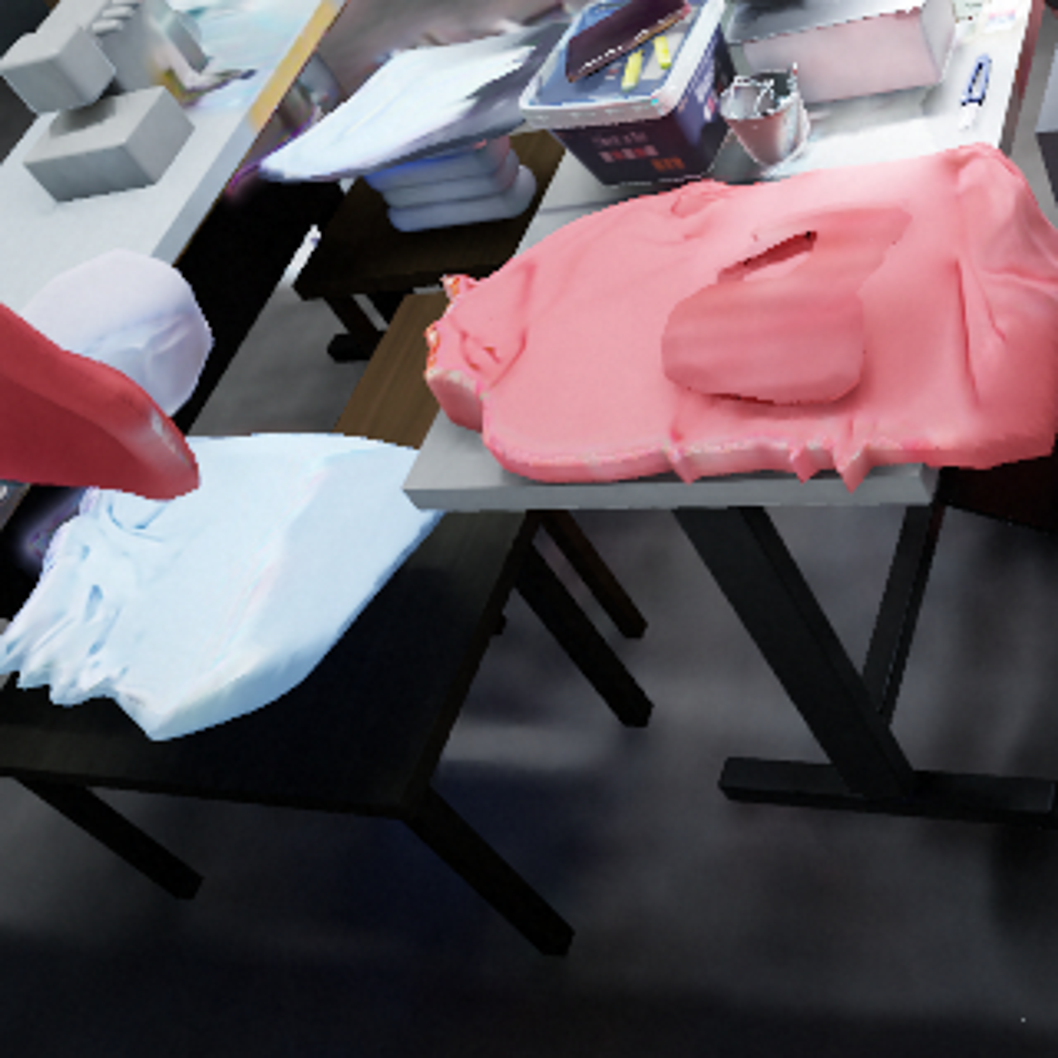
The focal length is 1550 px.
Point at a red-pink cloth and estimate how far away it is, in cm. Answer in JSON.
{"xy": [722, 352], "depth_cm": 140.8}
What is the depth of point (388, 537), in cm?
168.1
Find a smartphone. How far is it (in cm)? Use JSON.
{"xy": [616, 41], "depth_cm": 165.2}
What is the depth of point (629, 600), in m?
2.296
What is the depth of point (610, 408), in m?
1.446
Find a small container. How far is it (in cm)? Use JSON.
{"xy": [768, 133], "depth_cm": 161.4}
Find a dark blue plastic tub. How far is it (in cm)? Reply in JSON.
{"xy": [662, 143], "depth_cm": 165.0}
